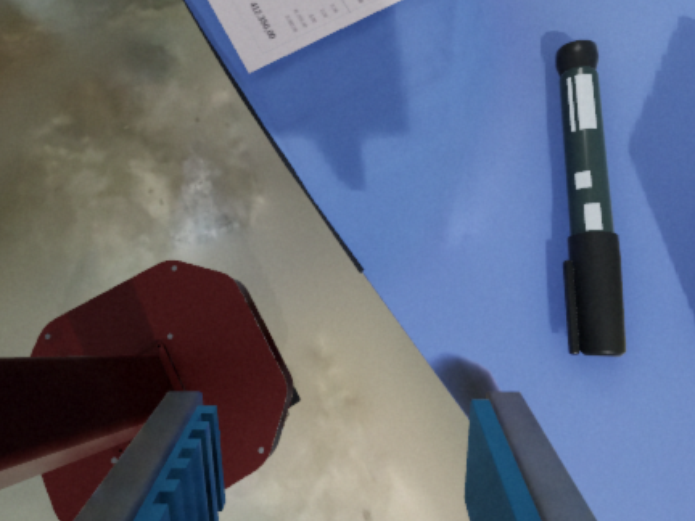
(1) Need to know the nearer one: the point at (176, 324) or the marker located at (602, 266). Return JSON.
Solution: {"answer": "marker located at (602, 266)"}
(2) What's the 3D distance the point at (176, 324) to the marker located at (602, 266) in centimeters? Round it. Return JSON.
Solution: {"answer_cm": 103}
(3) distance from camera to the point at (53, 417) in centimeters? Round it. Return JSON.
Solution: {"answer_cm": 64}
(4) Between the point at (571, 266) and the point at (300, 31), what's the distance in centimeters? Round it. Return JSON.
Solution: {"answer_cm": 16}
